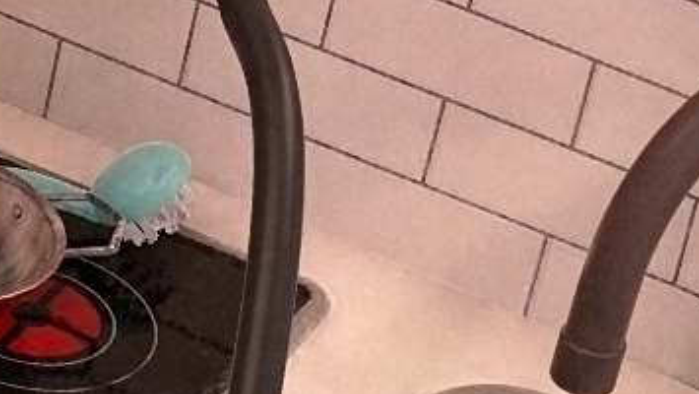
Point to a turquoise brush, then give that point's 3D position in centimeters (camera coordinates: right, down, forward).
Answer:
(142, 196), at (-7.4, 0.0, 166.6)

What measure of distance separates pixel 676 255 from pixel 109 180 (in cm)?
20.6

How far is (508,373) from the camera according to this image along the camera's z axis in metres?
1.680

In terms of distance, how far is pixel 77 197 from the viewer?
165.7 cm

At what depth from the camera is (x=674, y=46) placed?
1.642m

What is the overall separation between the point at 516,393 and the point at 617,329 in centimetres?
13.3

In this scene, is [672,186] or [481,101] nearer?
[672,186]

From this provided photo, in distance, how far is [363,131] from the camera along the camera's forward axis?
170.7 cm

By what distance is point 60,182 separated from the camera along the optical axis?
1.683 meters

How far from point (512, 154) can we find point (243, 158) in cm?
10.9

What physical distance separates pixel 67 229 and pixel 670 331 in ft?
0.728

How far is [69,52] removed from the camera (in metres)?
1.743

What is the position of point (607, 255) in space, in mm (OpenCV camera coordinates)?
(84, 19, 1518)

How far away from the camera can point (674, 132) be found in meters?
1.509

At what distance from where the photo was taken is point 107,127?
1.751m

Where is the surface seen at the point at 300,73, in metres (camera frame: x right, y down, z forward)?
(-0.018, -0.045, 1.708)

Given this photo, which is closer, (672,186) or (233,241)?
(672,186)
